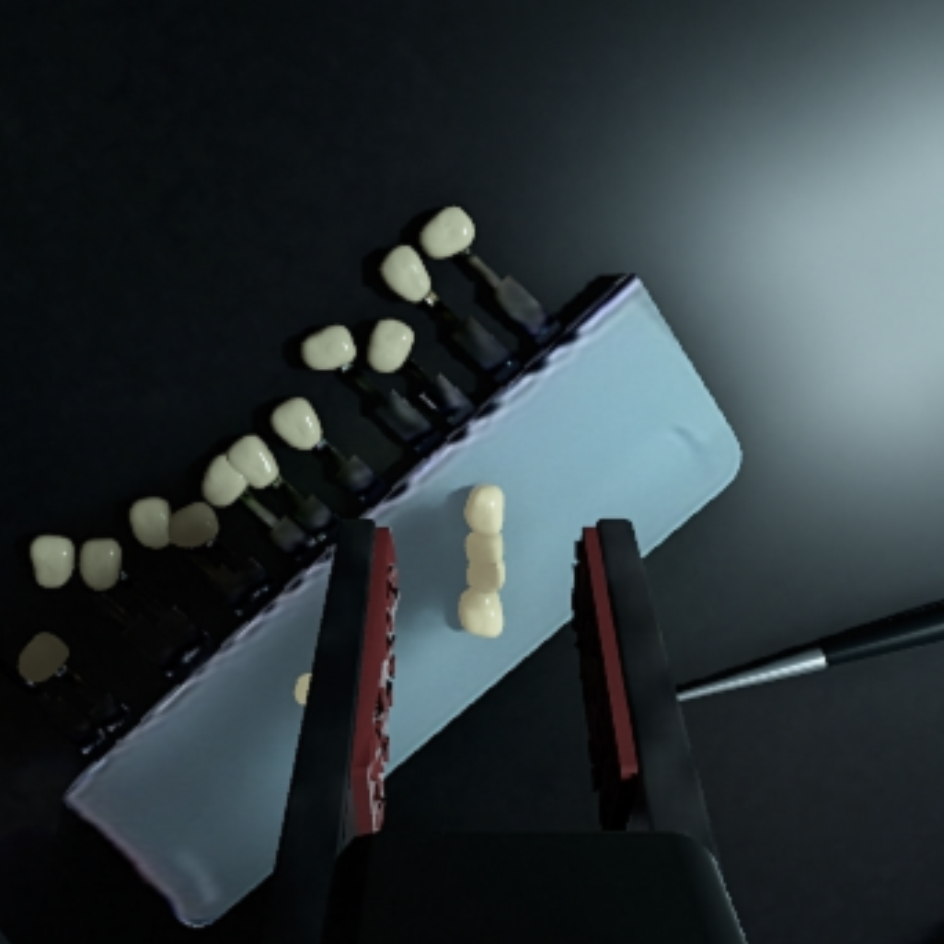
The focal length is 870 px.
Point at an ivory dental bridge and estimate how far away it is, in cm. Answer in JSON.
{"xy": [476, 608], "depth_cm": 16.3}
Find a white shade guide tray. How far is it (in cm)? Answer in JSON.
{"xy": [658, 454], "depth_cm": 16.5}
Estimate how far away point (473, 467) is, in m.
0.165
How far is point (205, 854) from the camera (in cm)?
17.8
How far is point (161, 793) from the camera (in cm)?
17.6
